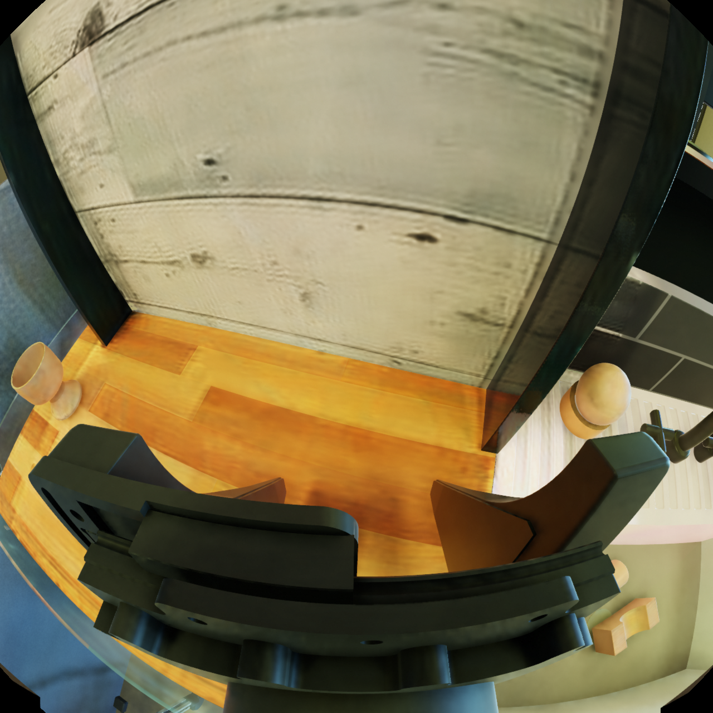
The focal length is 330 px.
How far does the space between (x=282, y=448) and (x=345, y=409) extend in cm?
4.7

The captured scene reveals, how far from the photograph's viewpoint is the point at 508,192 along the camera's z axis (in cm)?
10.6

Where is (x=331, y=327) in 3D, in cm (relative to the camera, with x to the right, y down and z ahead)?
(-1.6, -1.8, 20.9)

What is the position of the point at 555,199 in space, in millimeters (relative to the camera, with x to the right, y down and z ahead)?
(78, -61, 101)

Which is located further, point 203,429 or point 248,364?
point 248,364

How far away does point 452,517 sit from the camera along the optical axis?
118 mm

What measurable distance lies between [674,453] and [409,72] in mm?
295

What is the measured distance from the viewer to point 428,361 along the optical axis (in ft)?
0.681

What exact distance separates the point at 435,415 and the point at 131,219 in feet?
0.801

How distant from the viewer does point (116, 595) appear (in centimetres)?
2.7

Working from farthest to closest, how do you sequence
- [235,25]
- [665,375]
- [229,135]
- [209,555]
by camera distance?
[665,375] → [229,135] → [235,25] → [209,555]

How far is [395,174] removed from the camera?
0.116 m

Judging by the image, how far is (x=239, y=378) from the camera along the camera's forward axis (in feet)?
0.730

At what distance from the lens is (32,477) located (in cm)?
3.4

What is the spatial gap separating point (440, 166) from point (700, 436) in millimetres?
256

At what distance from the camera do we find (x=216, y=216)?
0.517 ft

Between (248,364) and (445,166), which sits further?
(248,364)

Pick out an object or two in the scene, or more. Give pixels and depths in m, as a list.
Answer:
- wooden ring [580, 431]: 0.181 m
- egg [609, 404]: 0.155 m
- wooden arch [604, 628]: 0.148 m
